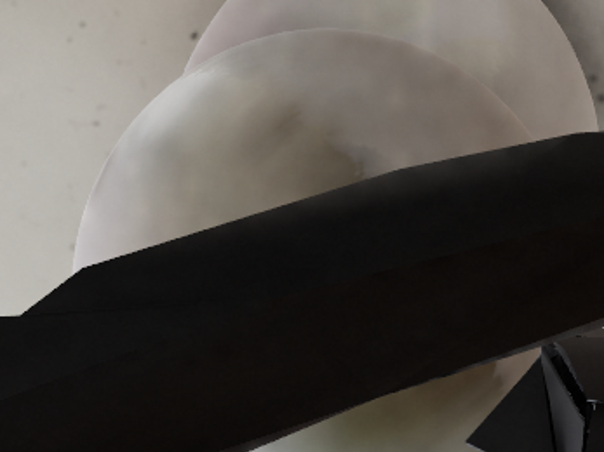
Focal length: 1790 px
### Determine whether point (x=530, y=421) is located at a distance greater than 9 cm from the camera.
Yes

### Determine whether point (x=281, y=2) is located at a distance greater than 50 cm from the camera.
No

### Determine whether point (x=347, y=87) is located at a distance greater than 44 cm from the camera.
No

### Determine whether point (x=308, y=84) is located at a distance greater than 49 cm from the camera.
No

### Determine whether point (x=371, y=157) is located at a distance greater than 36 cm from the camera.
No

